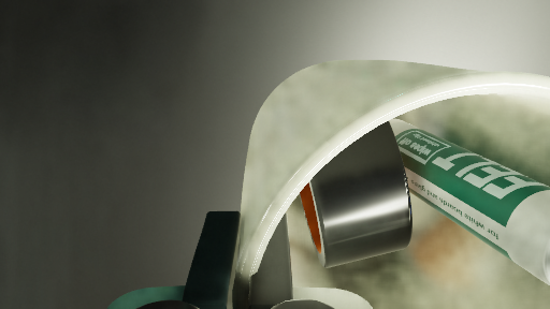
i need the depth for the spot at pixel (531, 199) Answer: It's roughly 4.6in from the lens.
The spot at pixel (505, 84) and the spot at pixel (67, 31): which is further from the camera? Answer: Farther: the spot at pixel (67, 31)
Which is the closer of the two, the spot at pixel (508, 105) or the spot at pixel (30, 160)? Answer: the spot at pixel (508, 105)
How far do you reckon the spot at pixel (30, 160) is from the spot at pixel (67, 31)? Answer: Roughly 3.2in in a straight line.
